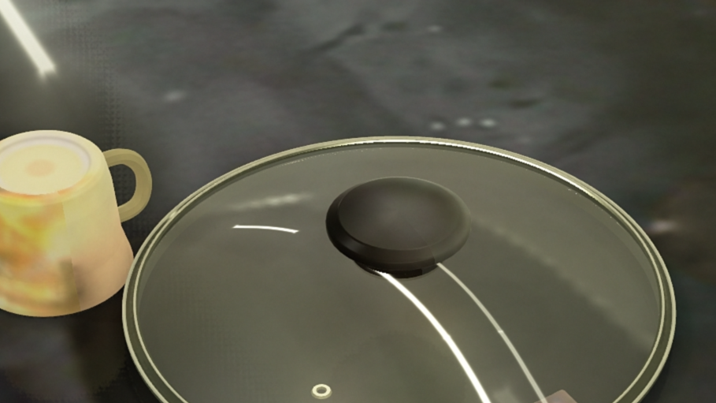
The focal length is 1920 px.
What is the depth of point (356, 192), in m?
0.811
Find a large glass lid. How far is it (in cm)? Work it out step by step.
Position in the image: (484, 333)
Endpoints: (123, 295), (674, 295)
Apparent size = 674 - 123 = 551 px
Physical size: about 23.6 cm
Depth = focal length * physical size / apparent size = 1920 * 23.6 / 551 = 82.2 cm
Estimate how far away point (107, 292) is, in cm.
83.4
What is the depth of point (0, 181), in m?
0.815
